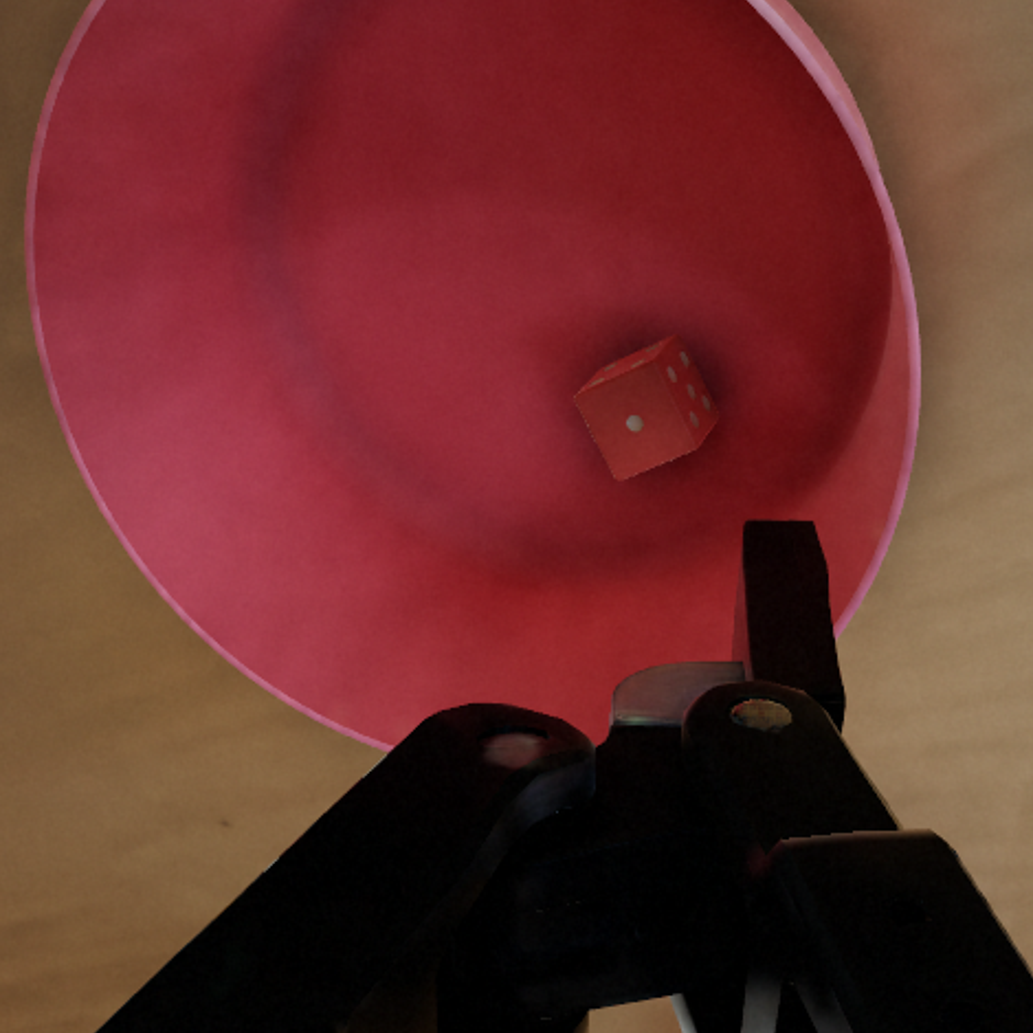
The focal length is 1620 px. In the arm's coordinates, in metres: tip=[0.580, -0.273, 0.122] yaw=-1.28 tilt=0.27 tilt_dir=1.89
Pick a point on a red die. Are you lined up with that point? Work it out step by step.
Red die: at (631, 407)
Spot straight below the gripper: (1019, 377)
Error right in the picture ≈ -0.053 m
Error up in the picture ≈ -0.006 m
Picture right, in the arm's axes = (cos(yaw), sin(yaw)) = (cos(-1.28), sin(-1.28)) = (0.287, -0.958)
Picture up, in the arm's axes = (-sin(yaw), cos(yaw)) = (0.958, 0.287)
Move = error right × picture right + error up × picture up = -0.053 × (0.287, -0.958) + (-0.006) × (0.958, 0.287) = (-0.021, 0.049) m
Target = tip + move = (0.580, -0.273) + (-0.021, 0.049) = (0.559, -0.224) m
Length of the move = √((-0.021)² + 0.049²) = 0.053 m
Lined up (within 0.02 m)? 0.053 ≥ 0.02, so no
